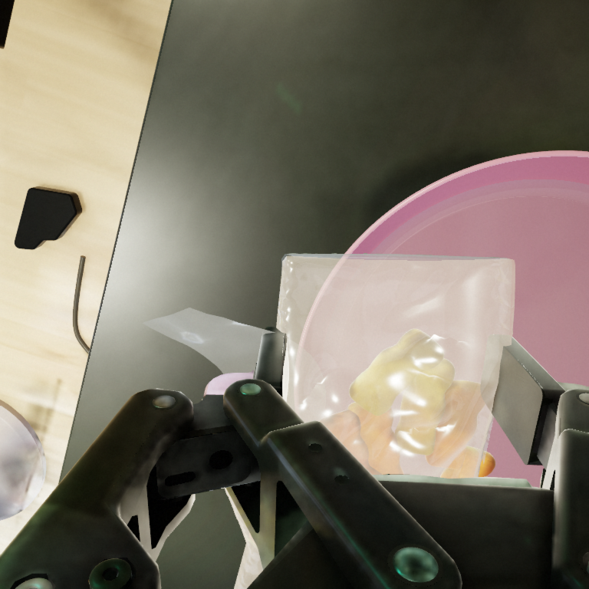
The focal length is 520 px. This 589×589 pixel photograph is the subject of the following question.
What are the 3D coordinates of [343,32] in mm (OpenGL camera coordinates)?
(18, 96, -191)

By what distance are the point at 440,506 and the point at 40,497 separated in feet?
4.278

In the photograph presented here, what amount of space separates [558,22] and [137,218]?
0.175 metres

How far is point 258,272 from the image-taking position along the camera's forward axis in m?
0.222

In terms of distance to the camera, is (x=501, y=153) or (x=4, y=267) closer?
(x=501, y=153)

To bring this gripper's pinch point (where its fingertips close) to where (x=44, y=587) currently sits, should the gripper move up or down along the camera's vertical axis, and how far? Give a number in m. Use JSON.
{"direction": "down", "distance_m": 0.019}

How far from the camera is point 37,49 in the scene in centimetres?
87.5

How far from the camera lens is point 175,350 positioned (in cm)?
23.5

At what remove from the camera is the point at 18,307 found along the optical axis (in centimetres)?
102.6

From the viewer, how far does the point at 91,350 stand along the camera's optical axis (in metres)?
0.236

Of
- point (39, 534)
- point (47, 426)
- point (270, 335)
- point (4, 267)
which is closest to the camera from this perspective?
point (39, 534)

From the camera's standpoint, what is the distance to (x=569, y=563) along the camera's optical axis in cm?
7.1

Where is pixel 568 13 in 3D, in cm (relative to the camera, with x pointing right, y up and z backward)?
(9.8, 10.0, -18.6)

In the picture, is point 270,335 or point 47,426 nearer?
point 270,335

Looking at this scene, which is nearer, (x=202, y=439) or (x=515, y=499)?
(x=515, y=499)

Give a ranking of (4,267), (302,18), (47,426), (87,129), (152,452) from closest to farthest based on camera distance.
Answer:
(152,452)
(302,18)
(87,129)
(4,267)
(47,426)

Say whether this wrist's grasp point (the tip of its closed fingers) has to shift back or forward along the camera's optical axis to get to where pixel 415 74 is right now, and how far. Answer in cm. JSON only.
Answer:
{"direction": "forward", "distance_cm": 2.5}

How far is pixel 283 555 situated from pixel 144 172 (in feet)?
0.556

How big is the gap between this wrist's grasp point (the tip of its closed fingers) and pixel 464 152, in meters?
0.089

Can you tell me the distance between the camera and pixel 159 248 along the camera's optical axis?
0.722ft

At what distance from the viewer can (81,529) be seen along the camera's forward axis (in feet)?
0.253

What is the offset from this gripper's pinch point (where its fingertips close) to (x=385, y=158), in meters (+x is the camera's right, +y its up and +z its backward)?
(0.008, 0.072, -0.035)

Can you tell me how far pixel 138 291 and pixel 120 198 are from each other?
78.4 cm

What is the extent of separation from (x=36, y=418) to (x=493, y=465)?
3.703ft

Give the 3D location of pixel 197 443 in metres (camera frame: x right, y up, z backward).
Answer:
(-0.021, -0.032, -0.111)

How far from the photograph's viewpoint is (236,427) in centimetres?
11.0
